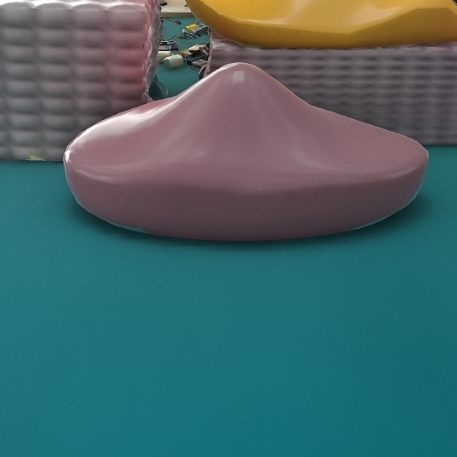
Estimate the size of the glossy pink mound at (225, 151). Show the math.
Real size ~ 37.0 cm
Edges: (65, 151), (427, 151)
Apparent size = 427 - 65 = 362 px
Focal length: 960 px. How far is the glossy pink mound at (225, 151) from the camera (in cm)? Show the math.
Distance = focal length * real size / apparent size = 960 * 37.0 / 362 = 98.1 cm
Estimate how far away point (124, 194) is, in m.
0.94
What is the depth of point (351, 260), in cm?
93.0
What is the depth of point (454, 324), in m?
0.84
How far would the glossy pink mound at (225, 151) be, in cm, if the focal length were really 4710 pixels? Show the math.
Distance = focal length * real size / apparent size = 4710 * 37.0 / 362 = 481.4 cm
